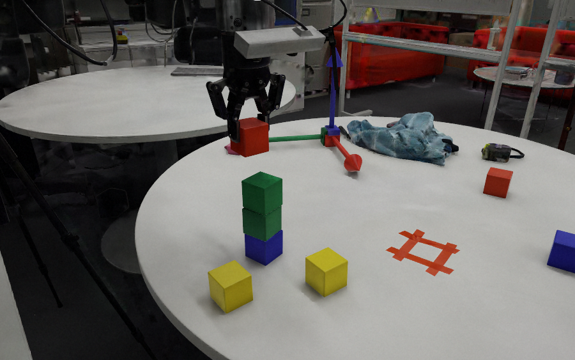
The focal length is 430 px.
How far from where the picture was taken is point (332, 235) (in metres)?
0.832

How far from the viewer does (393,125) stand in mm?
1400

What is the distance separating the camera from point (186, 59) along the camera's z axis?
8.135 ft

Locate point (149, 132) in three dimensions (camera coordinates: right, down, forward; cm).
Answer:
(-44.0, -15.0, 136.1)

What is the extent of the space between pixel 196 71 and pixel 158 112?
0.684 m

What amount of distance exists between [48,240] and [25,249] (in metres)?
0.105

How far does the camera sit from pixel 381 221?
34.62 inches

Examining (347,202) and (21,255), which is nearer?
(347,202)

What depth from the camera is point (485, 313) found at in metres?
0.639

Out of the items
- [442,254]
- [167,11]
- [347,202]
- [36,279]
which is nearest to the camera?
[442,254]

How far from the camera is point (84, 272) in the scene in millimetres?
1905

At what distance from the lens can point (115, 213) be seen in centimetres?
227.1

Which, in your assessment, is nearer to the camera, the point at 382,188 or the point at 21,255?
the point at 382,188

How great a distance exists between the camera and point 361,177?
1073 mm

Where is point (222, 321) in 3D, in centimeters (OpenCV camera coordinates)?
(-9.5, 20.7, 62.5)

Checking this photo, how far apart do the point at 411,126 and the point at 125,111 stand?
1016 mm

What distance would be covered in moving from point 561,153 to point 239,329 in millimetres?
1095
